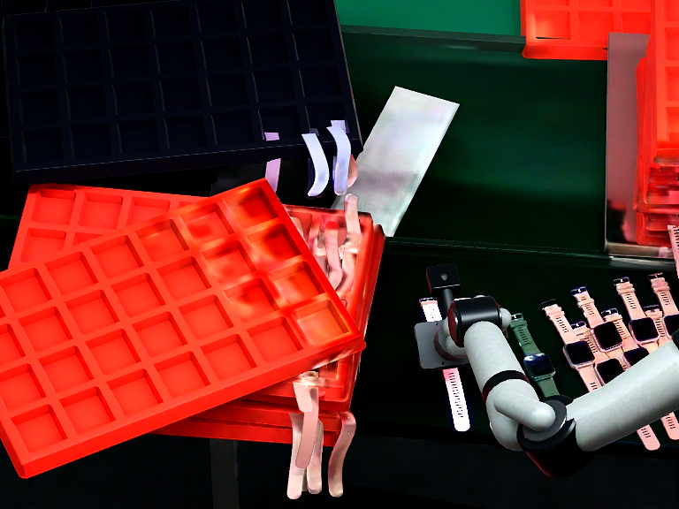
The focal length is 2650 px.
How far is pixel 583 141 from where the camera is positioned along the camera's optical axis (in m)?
4.100

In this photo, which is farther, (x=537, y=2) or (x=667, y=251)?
(x=537, y=2)

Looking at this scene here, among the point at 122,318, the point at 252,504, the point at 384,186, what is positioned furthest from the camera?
the point at 252,504

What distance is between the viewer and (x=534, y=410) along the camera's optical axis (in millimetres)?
3285

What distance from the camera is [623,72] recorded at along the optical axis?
4131 mm

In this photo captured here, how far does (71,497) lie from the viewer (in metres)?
4.610

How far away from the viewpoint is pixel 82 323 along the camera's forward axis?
368.7 centimetres

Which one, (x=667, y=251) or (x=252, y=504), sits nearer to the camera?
(x=667, y=251)

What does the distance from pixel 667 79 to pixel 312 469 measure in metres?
0.769

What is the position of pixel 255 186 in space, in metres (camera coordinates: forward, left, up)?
(3.829, 0.121, 0.099)

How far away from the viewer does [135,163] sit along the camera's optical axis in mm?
3835

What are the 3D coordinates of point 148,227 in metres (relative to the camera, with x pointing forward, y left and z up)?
(3.784, 0.272, 0.038)

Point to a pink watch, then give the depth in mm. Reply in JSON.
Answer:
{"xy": [460, 422], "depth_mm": 3735}

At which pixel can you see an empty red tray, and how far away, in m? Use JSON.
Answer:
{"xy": [138, 300], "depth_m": 3.714}

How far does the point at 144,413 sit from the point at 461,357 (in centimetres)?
44.1

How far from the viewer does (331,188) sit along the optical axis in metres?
4.034

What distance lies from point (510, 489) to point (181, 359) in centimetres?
114.6

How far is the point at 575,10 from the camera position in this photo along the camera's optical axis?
4.255 meters

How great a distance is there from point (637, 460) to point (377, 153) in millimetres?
911
